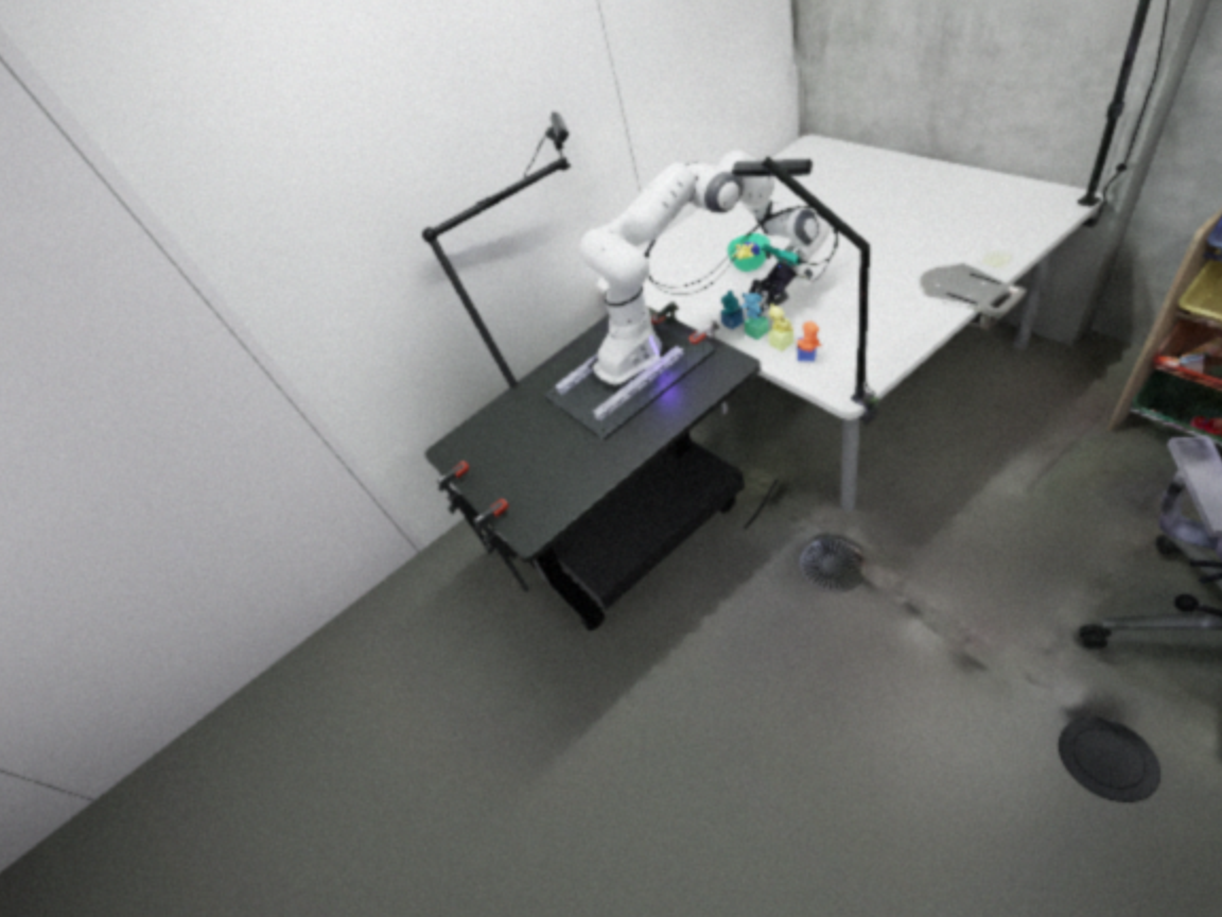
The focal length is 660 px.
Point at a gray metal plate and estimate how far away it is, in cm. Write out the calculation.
Pixel: (1004, 298)
Endpoints: (923, 275), (1009, 311)
Apparent span = sqrt((1009 - 923)^2 + (311 - 275)^2) = 93 px
Real span ≈ 28.1 cm
Depth = focal length * real span / apparent span = 660 * 28.1 / 93 = 199.4 cm
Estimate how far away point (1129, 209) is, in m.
2.146
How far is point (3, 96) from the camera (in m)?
1.420
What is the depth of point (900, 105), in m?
2.462
